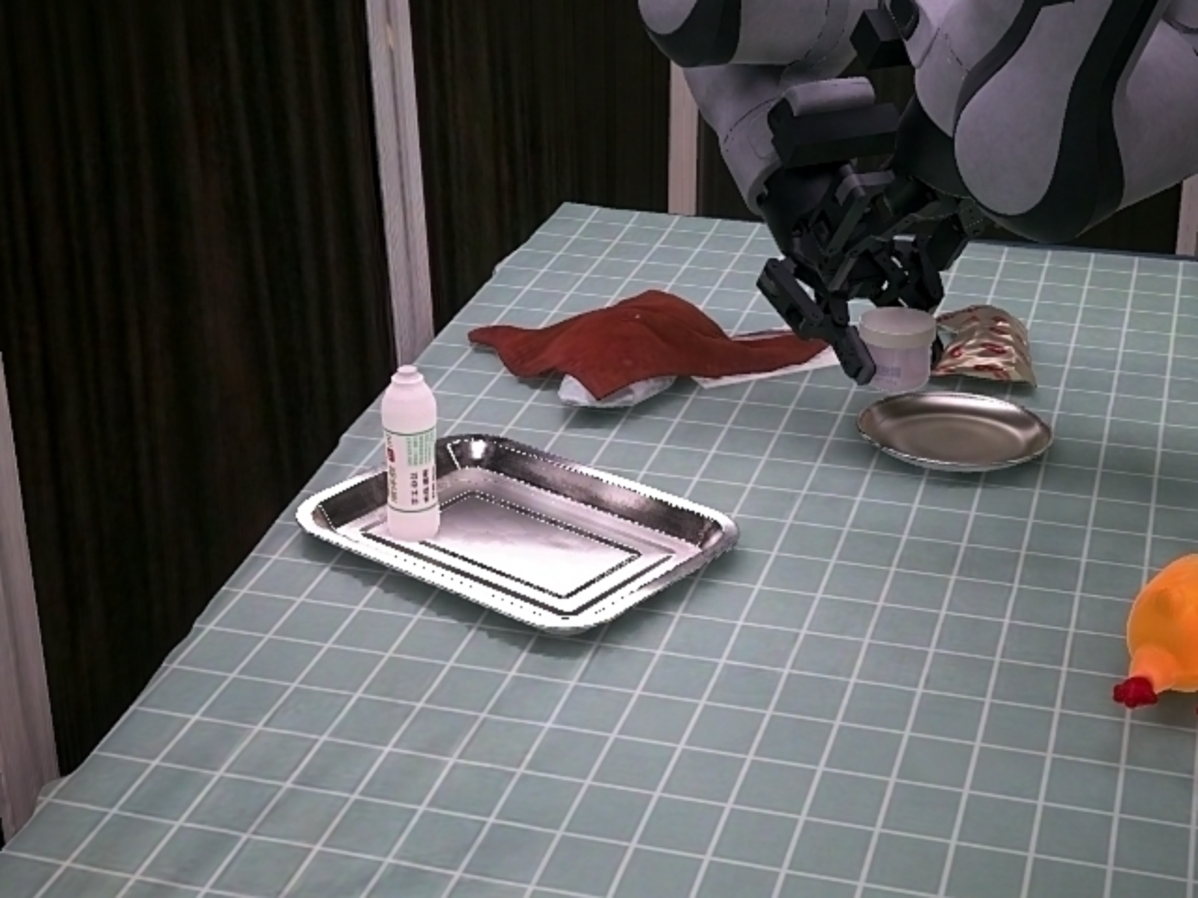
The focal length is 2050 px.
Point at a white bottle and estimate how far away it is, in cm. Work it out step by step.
Position in the image: (414, 502)
Endpoints: (387, 463), (434, 461)
Size in the image = √((434 − 387)² + (463 − 461)²) = 47 px
Physical size ≈ 2.9 cm
Distance from the camera = focal length × physical size ÷ size in the image = 2050 × 2.9 ÷ 47 = 126.5 cm
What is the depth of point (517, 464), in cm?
142.0
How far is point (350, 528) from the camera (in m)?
1.349
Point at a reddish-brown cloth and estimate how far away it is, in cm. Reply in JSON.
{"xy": [648, 339], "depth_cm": 155.5}
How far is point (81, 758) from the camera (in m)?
2.009
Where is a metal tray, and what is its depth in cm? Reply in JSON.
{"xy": [575, 575], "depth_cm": 129.1}
